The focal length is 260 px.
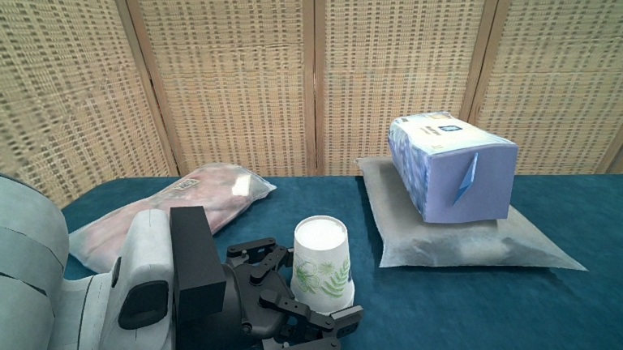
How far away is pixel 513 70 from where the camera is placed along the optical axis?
754mm

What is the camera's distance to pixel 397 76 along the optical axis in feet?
2.53

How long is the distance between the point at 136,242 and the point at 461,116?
0.91 m

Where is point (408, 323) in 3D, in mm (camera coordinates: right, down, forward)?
(104, 159, 274)

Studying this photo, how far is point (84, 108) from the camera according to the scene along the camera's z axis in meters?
0.57

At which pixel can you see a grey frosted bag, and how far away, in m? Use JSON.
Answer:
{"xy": [424, 237], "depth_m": 0.330}

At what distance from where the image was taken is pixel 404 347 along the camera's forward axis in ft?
0.83

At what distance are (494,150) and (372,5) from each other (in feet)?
1.95

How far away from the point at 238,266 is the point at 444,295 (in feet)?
0.79

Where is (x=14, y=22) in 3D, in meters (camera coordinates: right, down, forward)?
(-0.512, -0.263, 0.441)

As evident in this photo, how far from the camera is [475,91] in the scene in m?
0.78

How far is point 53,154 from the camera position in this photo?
50.4cm

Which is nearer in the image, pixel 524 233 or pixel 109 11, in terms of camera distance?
pixel 524 233

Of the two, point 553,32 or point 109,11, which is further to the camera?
point 553,32

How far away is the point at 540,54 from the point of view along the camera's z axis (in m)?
0.73

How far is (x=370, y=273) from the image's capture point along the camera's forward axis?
0.33 meters

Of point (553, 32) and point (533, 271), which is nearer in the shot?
point (533, 271)

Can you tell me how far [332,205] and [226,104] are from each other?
1.778ft
